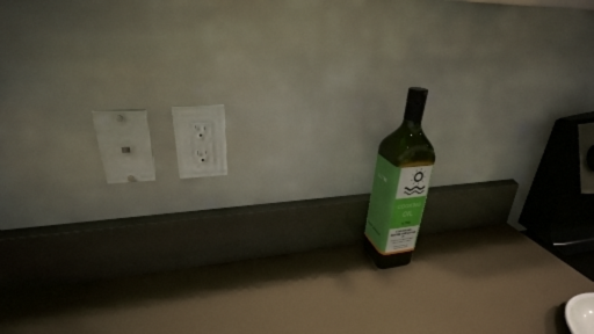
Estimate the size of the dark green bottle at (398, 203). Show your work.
Real size ≈ 29.9 cm
Endpoints: (387, 269), (415, 103)
Size in the image = √((415 - 387)² + (269 - 103)²) = 168 px
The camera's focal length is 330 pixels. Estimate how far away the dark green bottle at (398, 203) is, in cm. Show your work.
Distance = focal length · real size / size in the image = 330 · 29.9 / 168 = 58.7 cm
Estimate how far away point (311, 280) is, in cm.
57.7
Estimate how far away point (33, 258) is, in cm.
51.1
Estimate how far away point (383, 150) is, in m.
0.553
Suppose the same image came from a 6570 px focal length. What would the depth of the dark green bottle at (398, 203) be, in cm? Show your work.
Distance = focal length · real size / size in the image = 6570 · 29.9 / 168 = 1169.3 cm
